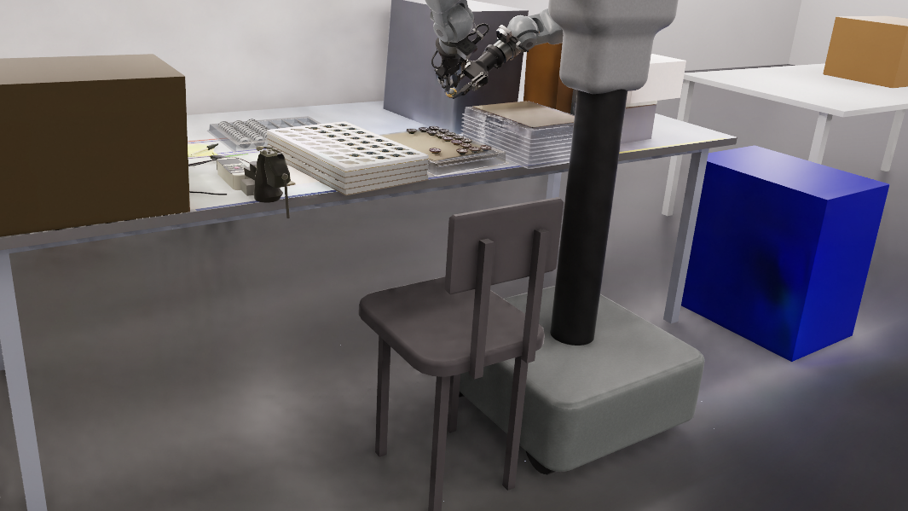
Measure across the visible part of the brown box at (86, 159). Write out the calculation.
True span ~ 37.8 cm
Endpoints: (73, 56), (95, 224)
Apparent span = sqrt((95 - 73)**2 + (224 - 56)**2) = 169 px
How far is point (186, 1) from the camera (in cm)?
242.3
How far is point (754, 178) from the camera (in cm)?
279.0
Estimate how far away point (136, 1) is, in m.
2.346
